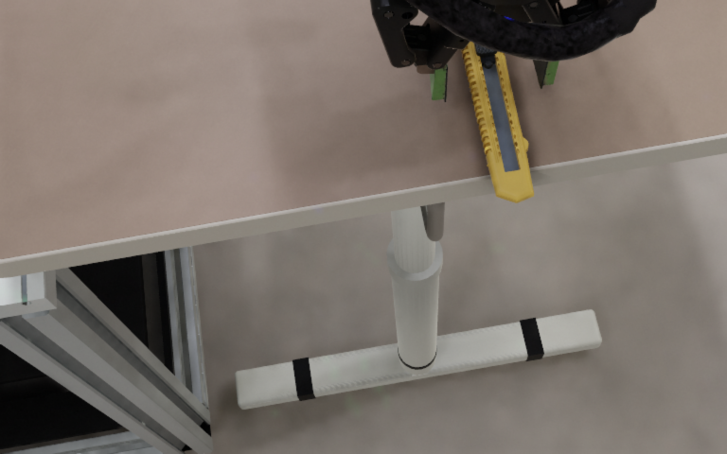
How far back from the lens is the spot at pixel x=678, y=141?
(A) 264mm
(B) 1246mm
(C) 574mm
C
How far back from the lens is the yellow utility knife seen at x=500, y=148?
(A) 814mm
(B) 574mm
B
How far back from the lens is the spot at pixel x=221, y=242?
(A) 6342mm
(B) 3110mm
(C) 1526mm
C
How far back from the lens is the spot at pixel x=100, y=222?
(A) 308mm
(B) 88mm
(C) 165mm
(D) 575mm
D
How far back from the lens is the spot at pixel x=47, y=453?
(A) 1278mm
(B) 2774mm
A
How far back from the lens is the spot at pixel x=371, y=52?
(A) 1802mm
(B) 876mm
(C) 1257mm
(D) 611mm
D
